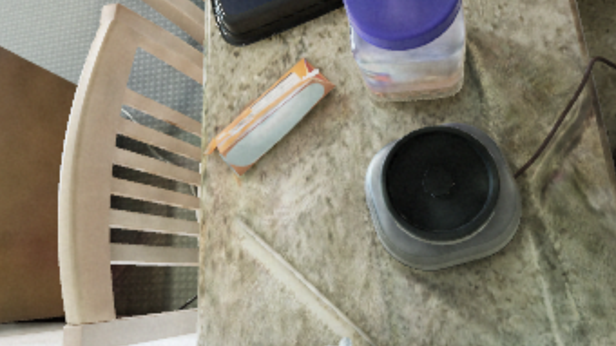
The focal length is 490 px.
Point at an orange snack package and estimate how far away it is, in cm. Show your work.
Location: (269, 129)
Endpoints: (224, 159), (318, 70)
Span in the image = sqrt((318 - 224)^2 + (159 - 70)^2) = 129 px
Actual span: about 16.4 cm
Depth = focal length * actual span / span in the image = 490 * 16.4 / 129 = 62.3 cm
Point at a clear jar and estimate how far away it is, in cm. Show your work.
Location: (437, 66)
Endpoints: (357, 68), (465, 42)
Span in the image = sqrt((465 - 357)^2 + (68 - 42)^2) = 111 px
Actual span: about 11.2 cm
Depth = focal length * actual span / span in the image = 490 * 11.2 / 111 = 49.4 cm
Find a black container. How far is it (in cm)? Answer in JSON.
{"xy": [243, 6], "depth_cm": 67.5}
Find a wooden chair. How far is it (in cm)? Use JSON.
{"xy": [91, 330], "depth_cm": 58.8}
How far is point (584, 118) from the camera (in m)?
0.55
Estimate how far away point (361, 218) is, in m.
0.59
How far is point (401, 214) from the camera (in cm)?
46.6
